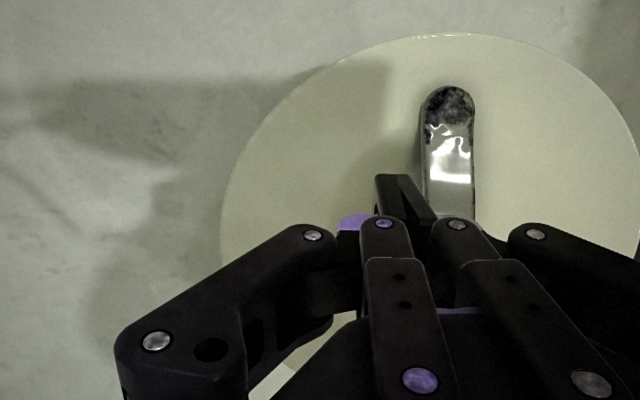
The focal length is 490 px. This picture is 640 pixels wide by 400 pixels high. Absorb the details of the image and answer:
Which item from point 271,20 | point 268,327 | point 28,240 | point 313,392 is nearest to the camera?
point 313,392

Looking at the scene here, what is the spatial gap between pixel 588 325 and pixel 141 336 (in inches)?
4.07

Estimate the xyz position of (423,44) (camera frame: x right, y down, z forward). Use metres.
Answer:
(0.043, -0.065, 0.205)

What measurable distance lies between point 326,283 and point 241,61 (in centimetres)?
22.7

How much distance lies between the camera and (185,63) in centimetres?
31.3

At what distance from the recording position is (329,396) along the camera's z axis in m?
0.078

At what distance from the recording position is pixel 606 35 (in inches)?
12.30

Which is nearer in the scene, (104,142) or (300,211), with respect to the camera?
(300,211)

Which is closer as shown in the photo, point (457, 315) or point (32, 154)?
point (457, 315)

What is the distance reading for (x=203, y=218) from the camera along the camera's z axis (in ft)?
1.181

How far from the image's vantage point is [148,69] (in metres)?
0.313

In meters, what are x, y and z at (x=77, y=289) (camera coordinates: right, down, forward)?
(-0.192, 0.071, 0.384)

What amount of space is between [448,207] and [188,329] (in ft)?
0.483

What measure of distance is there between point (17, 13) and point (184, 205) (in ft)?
0.519

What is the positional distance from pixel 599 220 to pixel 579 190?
21 millimetres

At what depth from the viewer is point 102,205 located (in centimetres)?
35.3

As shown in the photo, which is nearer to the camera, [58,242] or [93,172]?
[93,172]

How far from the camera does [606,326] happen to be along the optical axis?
110 mm

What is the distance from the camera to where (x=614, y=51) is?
317 mm

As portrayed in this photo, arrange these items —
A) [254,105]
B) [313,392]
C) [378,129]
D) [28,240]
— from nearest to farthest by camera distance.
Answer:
1. [313,392]
2. [378,129]
3. [254,105]
4. [28,240]

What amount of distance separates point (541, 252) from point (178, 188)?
11.03 inches

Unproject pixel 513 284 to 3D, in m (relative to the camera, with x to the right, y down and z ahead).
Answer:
(0.037, 0.016, 0.096)

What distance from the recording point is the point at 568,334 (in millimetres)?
83
